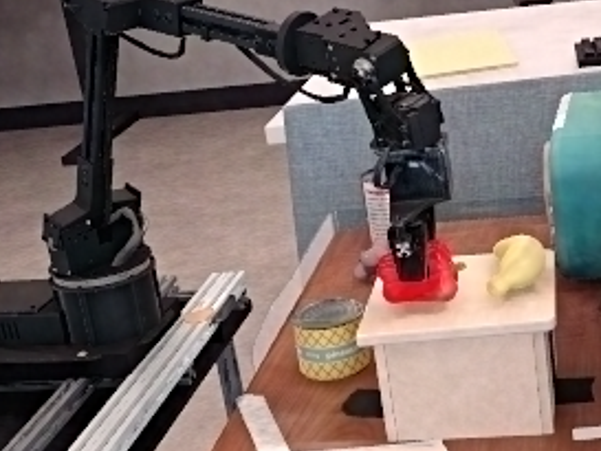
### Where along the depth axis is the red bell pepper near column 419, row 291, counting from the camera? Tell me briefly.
93.4 cm.

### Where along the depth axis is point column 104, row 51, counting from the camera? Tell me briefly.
108.2 cm.

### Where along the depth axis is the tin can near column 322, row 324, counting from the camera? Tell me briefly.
108.2 cm.

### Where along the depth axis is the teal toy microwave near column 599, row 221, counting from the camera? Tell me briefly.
115.8 cm.

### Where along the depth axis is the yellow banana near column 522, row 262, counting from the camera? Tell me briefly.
93.9 cm.

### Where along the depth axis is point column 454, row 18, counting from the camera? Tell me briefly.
234.8 cm.

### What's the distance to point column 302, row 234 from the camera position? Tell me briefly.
151.9 cm or so.

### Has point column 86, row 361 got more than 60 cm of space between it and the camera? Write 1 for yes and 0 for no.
1

